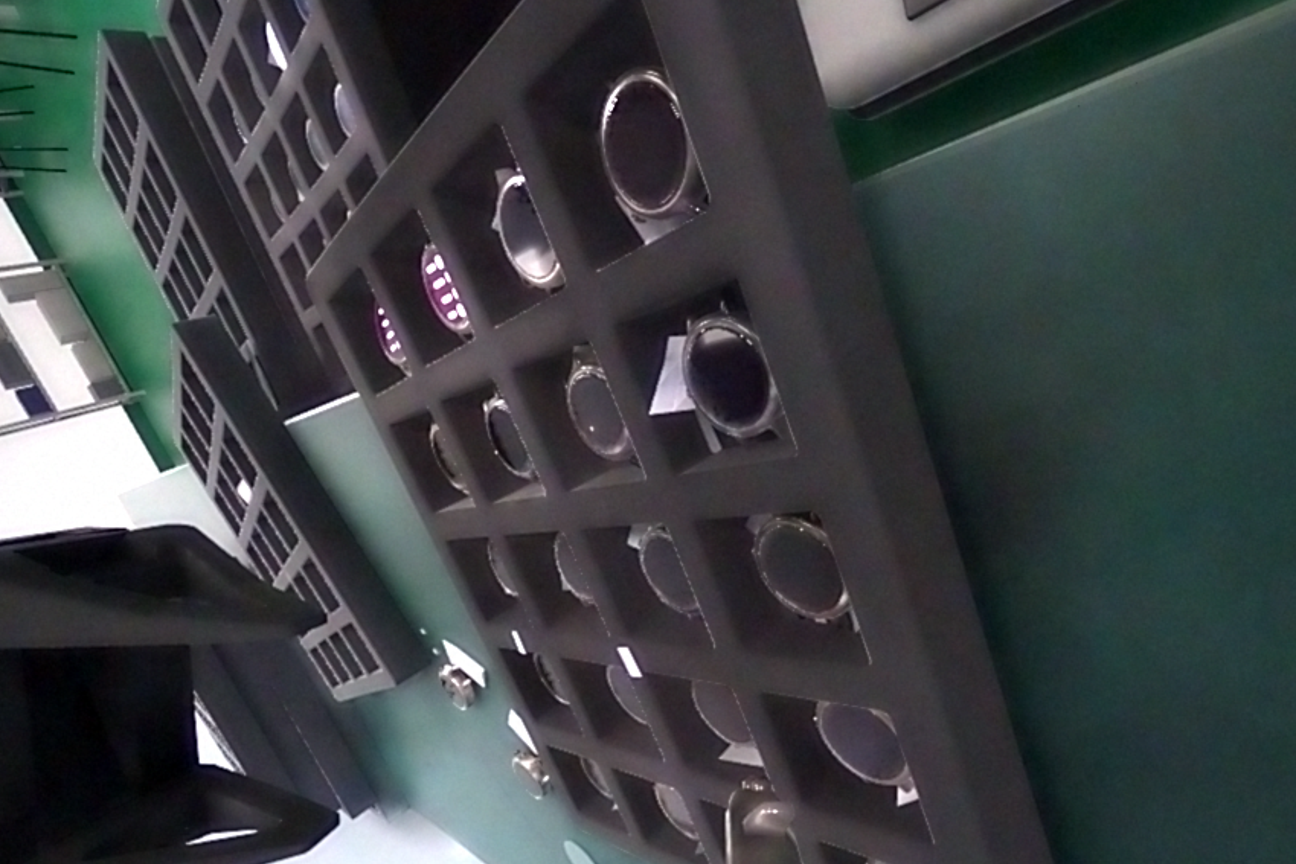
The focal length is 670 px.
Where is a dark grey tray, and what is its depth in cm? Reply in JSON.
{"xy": [227, 412], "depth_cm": 58.8}
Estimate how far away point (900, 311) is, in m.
0.192
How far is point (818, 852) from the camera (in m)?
0.270
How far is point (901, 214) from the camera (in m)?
0.180
